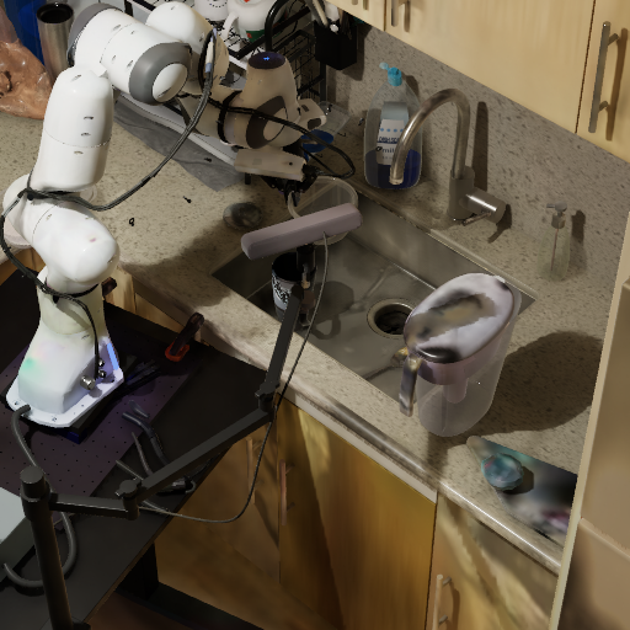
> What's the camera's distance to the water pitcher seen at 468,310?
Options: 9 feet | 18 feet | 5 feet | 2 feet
9 feet
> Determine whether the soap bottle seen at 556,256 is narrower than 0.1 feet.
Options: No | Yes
No
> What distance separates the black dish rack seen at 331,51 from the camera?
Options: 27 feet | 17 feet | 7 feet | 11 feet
11 feet
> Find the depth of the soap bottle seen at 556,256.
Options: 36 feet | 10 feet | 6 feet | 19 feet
10 feet
